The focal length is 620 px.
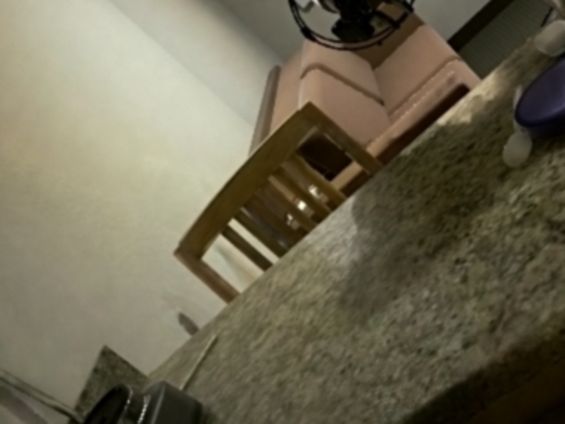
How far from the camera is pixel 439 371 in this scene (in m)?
0.582

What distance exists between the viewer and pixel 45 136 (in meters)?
1.509

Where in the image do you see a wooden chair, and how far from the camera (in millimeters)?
(271, 155), 1426 millimeters

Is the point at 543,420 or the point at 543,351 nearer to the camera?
the point at 543,351

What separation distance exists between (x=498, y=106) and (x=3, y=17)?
1500mm

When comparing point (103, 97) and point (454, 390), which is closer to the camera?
point (454, 390)

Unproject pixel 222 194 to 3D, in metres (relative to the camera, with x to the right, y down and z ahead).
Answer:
(-0.142, -0.043, 1.437)

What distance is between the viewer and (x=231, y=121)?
2557mm

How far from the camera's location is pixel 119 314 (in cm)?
129.1

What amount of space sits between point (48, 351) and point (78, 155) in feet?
2.040

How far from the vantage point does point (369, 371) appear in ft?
2.175

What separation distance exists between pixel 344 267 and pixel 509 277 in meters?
0.300

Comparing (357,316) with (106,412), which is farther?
(106,412)

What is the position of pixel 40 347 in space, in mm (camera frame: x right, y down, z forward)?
(-426, 236, 1084)

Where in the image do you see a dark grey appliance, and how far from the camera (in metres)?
(155, 423), 0.812 metres

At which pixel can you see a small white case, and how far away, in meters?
(561, 31), 0.779 meters

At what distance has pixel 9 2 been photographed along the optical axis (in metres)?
1.833

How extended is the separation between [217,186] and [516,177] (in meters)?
1.434

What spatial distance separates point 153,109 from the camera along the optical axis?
2082 mm

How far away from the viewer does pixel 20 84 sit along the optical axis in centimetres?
157.8
